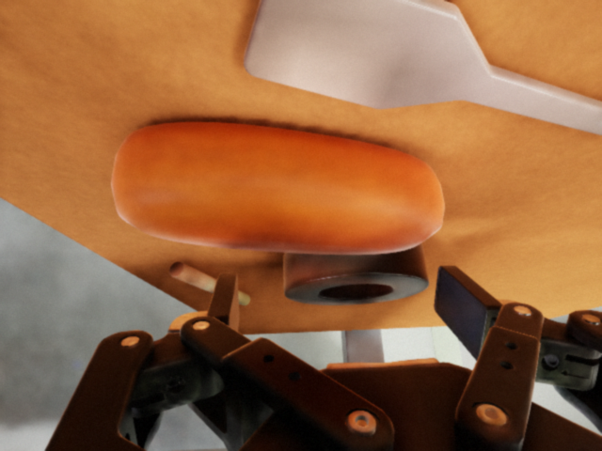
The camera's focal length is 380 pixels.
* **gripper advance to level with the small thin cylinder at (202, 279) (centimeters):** 3
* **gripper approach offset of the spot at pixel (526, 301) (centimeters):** 12
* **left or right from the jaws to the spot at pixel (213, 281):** left
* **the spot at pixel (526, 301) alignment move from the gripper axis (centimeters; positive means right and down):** [+19, +9]
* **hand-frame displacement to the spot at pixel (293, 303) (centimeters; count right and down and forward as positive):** [-1, +7, +11]
